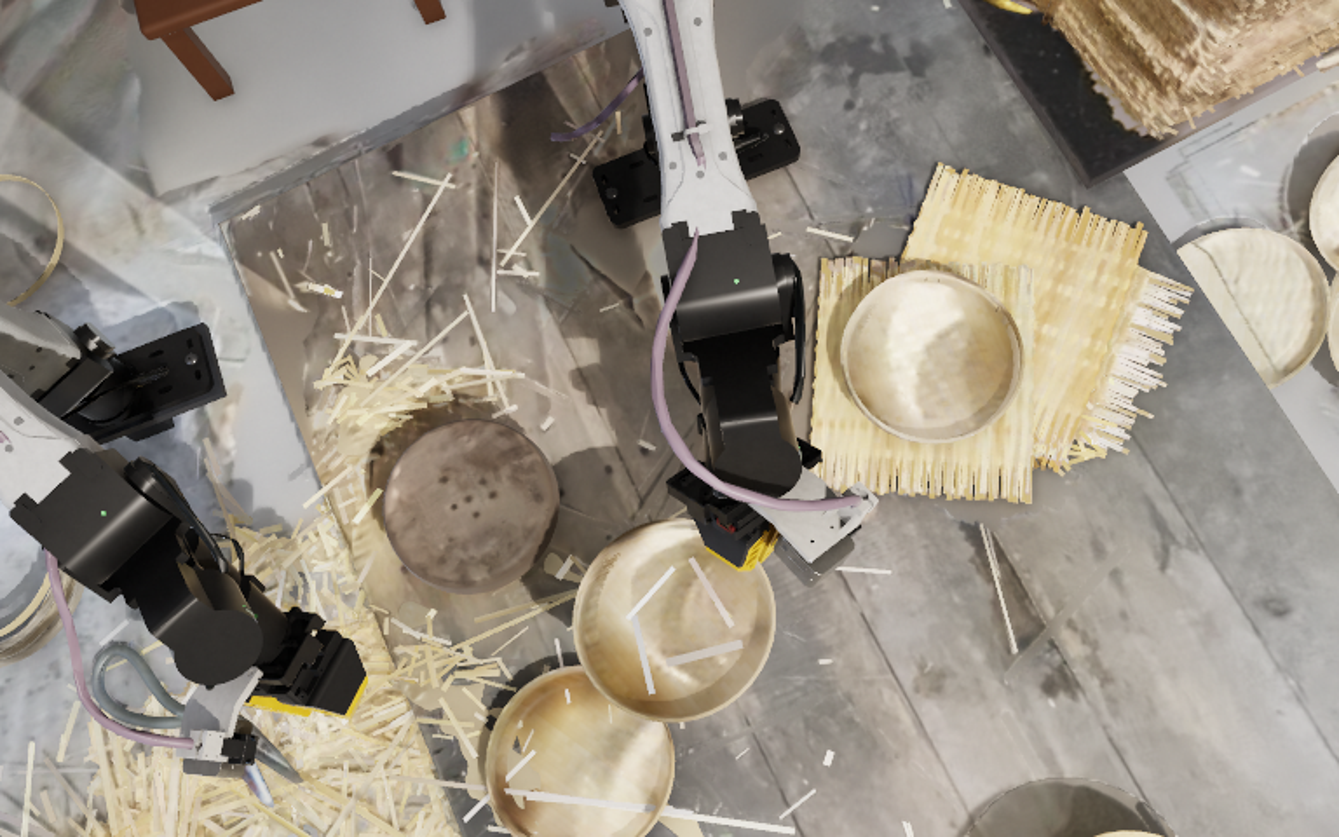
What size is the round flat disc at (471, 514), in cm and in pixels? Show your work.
Real size ≈ 15.5 cm
Endpoints: (471, 418), (471, 594)
Size in pixels = 594 − 418 = 176 px
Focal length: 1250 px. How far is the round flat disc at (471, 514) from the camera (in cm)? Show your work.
Distance = focal length × real size ÷ size in pixels = 1250 × 15.5 ÷ 176 = 110.1 cm
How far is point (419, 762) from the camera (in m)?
1.182
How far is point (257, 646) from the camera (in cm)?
83.6
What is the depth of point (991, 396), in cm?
113.1
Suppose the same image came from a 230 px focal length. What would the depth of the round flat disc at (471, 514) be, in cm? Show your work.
Distance = focal length × real size ÷ size in pixels = 230 × 15.5 ÷ 176 = 20.3 cm
